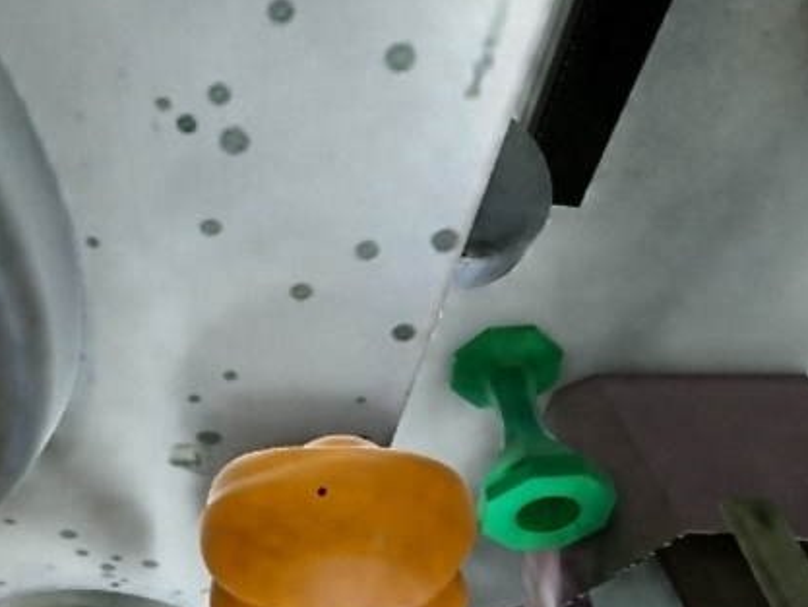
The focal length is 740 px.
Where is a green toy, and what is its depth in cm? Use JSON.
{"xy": [539, 483], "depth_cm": 70.8}
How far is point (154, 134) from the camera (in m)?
0.077
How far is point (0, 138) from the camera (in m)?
0.071
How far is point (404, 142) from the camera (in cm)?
7.8
